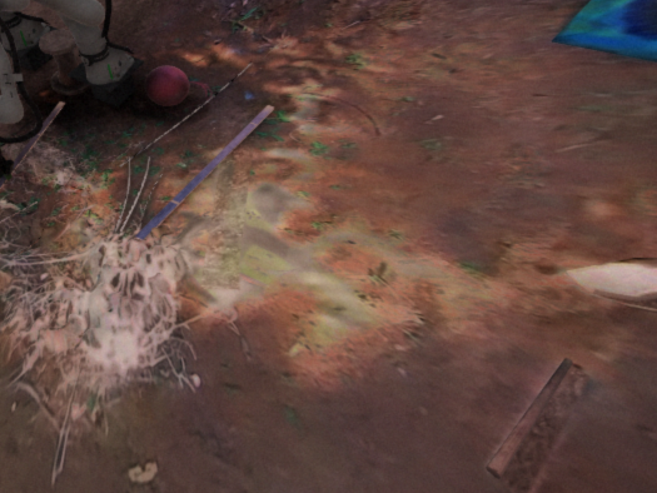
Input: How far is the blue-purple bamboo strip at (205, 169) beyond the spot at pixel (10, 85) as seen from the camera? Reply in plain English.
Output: By about 36 cm.
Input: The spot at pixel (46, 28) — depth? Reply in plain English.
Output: The depth is 269 cm.
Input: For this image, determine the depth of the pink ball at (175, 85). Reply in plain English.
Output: Estimated at 251 cm.
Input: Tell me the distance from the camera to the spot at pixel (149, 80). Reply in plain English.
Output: 251 cm.
